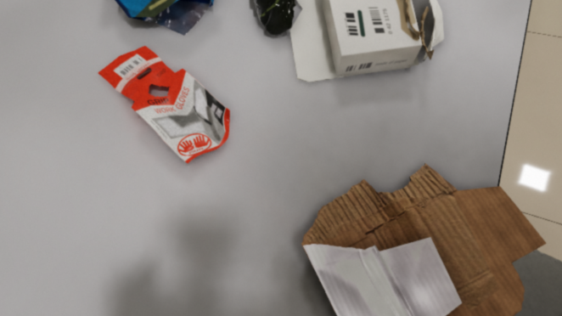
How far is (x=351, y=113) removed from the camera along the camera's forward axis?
0.29 meters

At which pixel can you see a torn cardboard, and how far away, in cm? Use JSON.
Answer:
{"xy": [385, 253], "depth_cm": 23.2}

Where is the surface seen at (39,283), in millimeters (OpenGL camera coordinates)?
(-200, -104, -248)

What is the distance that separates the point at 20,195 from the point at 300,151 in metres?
0.26

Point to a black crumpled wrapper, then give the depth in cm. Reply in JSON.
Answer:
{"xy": [280, 1], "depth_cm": 29.3}

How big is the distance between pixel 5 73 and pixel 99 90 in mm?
126

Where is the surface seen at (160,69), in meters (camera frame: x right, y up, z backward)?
(-0.118, 0.086, -0.302)

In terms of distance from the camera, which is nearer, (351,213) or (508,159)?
(351,213)

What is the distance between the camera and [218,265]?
0.25 meters

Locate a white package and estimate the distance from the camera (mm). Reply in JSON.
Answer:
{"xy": [344, 42], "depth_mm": 272}

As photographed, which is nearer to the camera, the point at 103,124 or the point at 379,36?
the point at 379,36

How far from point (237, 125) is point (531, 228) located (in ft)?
0.72

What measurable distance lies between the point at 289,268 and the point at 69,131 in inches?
9.50

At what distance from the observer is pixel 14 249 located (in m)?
0.26

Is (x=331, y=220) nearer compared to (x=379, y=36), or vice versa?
(x=331, y=220)

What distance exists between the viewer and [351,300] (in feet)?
0.71

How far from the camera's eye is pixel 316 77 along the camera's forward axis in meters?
0.30

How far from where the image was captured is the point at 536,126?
1.08m

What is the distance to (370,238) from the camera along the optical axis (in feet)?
0.82

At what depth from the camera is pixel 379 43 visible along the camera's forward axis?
0.27 m
